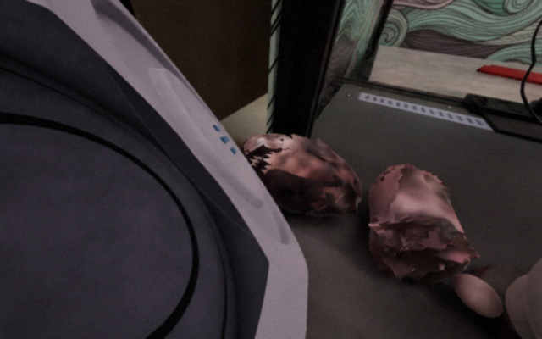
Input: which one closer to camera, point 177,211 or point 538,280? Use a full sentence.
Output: In the depth comparison of point 177,211 and point 538,280, the closer one is point 538,280.
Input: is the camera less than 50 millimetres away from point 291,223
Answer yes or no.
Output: no
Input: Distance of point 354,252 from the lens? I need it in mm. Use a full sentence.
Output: Point 354,252 lies at roughly 94 millimetres from the camera.
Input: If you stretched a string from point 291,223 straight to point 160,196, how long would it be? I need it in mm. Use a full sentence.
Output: A string stretched from point 291,223 to point 160,196 would measure 70 millimetres.
